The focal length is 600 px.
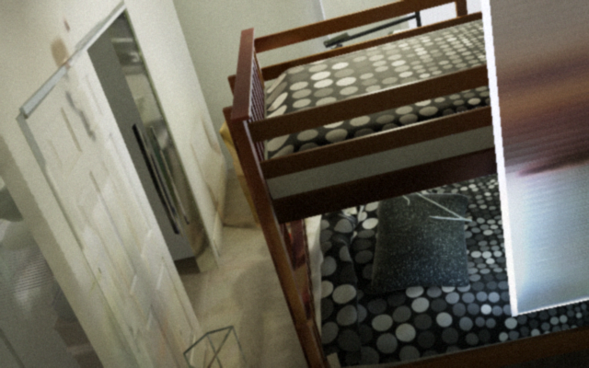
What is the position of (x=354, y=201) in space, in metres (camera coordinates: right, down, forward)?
(0.216, 0.061, 2.161)

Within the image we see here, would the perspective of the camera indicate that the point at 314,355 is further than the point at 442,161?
Yes

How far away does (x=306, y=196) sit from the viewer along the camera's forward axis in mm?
2143

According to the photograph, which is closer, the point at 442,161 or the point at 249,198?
the point at 442,161

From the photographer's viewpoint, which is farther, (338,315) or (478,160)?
(338,315)

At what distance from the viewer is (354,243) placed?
3.031 meters

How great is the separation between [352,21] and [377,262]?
113.7 centimetres

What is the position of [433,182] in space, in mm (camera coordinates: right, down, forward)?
(494, -5, 2139)

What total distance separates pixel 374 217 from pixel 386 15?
1.032 meters

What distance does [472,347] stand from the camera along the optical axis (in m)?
2.472

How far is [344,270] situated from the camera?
2.784 m

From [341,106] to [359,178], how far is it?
0.976 feet

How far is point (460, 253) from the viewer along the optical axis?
8.792 feet

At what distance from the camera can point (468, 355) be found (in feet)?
8.405

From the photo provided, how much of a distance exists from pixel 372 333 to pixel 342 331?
0.435 feet

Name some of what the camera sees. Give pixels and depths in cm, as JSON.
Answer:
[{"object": "dark speckled pillow", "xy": [433, 262], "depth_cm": 260.3}]

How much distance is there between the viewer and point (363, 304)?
2.683 meters

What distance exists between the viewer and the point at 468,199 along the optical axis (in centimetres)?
311.8
